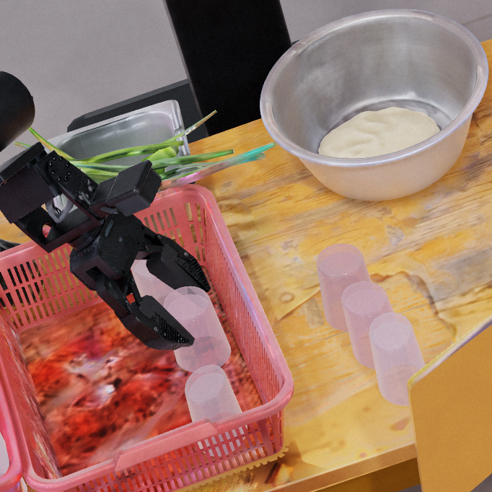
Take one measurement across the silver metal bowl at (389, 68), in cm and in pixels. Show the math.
Actual size ≈ 26.3 cm
Edges: (312, 173), (448, 18)
Apparent size = √((448 - 312)² + (173 - 18)²) = 206 px
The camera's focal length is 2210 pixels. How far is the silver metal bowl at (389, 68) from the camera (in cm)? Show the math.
Distance = focal length × actual size / apparent size = 2210 × 26.3 / 206 = 282.2 cm
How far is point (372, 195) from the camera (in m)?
2.65
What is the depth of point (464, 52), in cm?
267.1
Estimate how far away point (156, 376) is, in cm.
257.0
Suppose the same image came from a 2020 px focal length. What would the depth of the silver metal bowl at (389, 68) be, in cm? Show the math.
Distance = focal length × actual size / apparent size = 2020 × 26.3 / 206 = 257.9 cm
